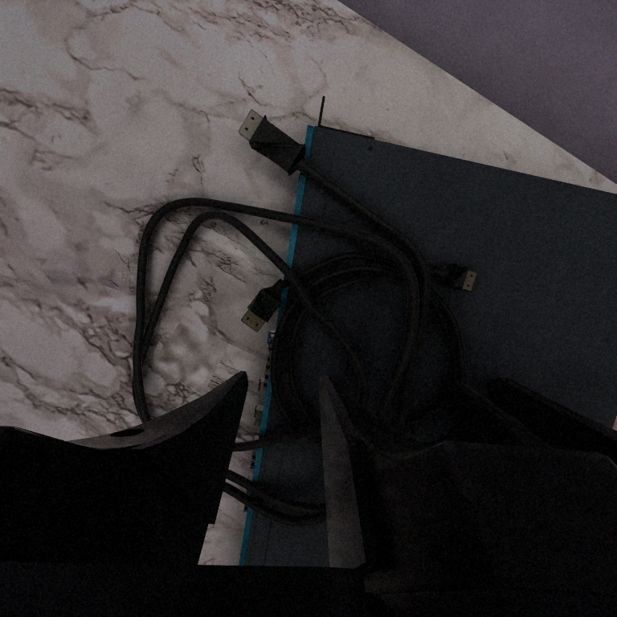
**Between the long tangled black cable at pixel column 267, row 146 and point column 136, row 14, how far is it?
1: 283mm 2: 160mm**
2

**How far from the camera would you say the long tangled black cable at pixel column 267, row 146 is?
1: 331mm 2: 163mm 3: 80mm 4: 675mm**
2

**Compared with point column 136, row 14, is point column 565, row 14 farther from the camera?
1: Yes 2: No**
2

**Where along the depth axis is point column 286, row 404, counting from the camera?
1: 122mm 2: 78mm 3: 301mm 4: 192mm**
4

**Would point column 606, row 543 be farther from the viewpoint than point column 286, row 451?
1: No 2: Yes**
1

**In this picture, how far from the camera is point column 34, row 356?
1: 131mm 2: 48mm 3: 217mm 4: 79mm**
3

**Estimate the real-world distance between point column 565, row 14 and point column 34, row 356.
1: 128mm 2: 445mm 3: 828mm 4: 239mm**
2

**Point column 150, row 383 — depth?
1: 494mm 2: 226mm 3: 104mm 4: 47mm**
2

